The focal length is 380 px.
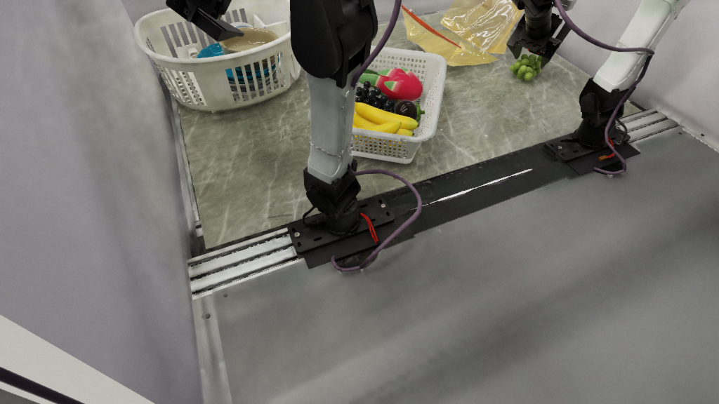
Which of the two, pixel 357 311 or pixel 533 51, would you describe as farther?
pixel 533 51

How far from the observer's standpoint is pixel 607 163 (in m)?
0.84

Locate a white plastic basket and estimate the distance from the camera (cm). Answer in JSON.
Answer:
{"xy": [436, 66], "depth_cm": 95.9}

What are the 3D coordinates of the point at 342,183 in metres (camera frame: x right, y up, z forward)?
(-0.028, 0.030, 0.617)

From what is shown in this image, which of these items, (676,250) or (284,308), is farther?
(676,250)

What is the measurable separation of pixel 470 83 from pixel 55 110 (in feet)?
3.15

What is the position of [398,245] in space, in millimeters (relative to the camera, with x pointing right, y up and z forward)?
(72, -81, 700)

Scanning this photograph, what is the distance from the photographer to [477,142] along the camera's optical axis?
90.0 cm

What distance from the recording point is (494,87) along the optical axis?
1054 millimetres

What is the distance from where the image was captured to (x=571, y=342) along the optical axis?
582 millimetres

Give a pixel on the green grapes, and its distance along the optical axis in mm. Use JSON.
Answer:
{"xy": [520, 71], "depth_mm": 1030}

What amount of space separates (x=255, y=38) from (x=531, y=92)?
2.506 ft

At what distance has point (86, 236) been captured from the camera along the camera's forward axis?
34.5 centimetres

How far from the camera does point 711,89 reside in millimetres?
864

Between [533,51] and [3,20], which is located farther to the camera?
[533,51]

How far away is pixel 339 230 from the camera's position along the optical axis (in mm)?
691

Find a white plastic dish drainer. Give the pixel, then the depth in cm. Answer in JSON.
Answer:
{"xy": [266, 15], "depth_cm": 112.4}

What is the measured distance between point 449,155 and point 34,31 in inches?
28.70

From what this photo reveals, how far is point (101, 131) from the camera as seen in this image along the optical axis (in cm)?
47.3

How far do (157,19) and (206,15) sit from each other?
0.49m
